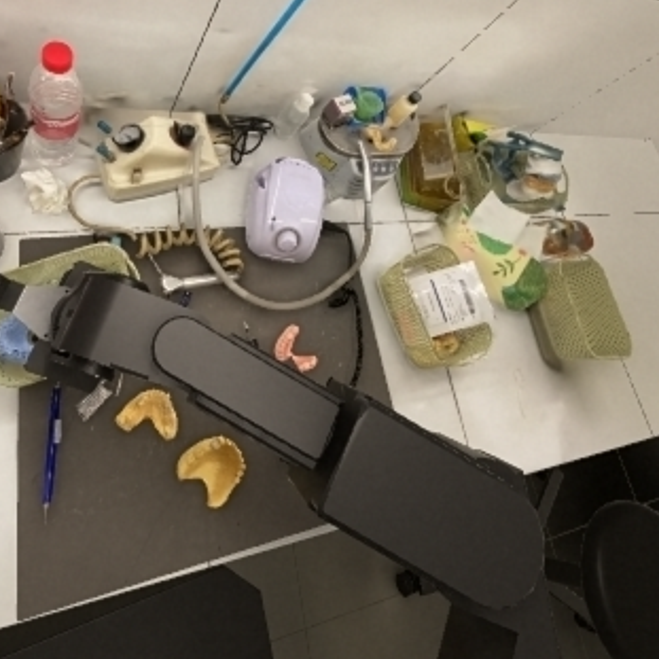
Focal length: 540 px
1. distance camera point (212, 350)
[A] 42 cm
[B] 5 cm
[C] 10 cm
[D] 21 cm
A
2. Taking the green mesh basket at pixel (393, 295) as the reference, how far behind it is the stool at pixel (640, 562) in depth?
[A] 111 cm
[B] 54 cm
B
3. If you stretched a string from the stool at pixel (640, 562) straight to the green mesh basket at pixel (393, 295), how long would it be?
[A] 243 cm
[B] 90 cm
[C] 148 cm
B
